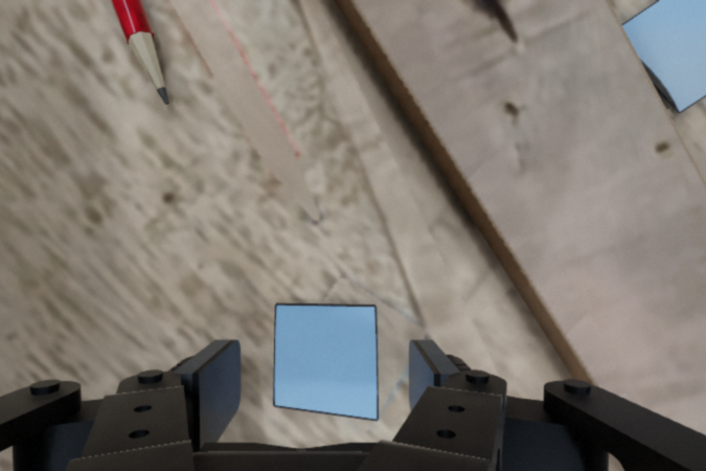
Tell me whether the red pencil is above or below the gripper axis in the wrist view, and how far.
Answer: 10.2 cm up in the wrist view.
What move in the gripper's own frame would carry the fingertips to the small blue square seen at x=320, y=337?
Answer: Should be 0.2 cm left, 0.7 cm up and 1.9 cm forward.
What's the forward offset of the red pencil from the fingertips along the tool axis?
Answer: About 1.5 cm along the axis.
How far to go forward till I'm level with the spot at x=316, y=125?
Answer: Around 2.2 cm to go.
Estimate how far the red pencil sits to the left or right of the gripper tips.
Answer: It comes to 5.9 cm left.
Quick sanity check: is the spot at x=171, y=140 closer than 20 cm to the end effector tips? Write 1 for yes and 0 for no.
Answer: 1
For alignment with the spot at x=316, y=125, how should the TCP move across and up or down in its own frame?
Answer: The sideways and vertical offset from the gripper's axis to the spot at x=316, y=125 is 0.4 cm left and 8.1 cm up.
